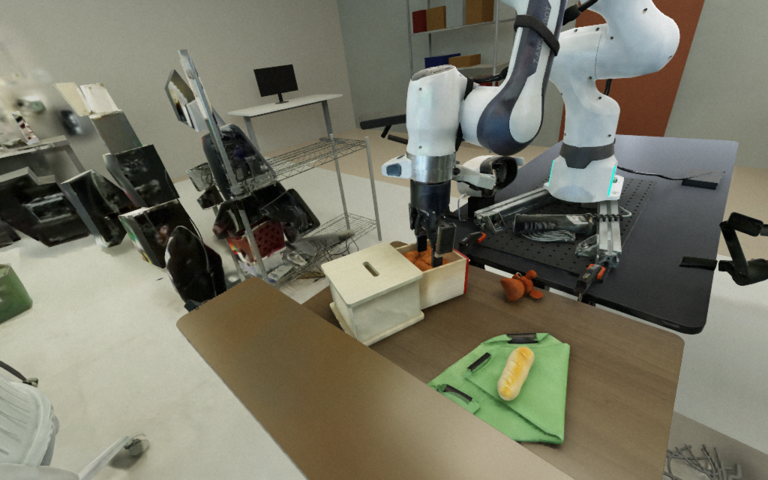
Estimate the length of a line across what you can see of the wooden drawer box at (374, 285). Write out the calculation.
Actual size ≈ 18.0 cm
Edges: (361, 249), (392, 334)
Apparent size = √((392 - 361)² + (334 - 249)²) = 90 px
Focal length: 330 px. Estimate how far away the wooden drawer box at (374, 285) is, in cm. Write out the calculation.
Depth = focal length · actual size / apparent size = 330 · 18.0 / 90 = 66.0 cm
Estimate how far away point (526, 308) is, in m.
0.642
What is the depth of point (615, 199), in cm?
82.9
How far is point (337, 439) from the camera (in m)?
0.339
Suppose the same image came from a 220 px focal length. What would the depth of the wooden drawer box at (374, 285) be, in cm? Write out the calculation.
Depth = focal length · actual size / apparent size = 220 · 18.0 / 90 = 44.0 cm
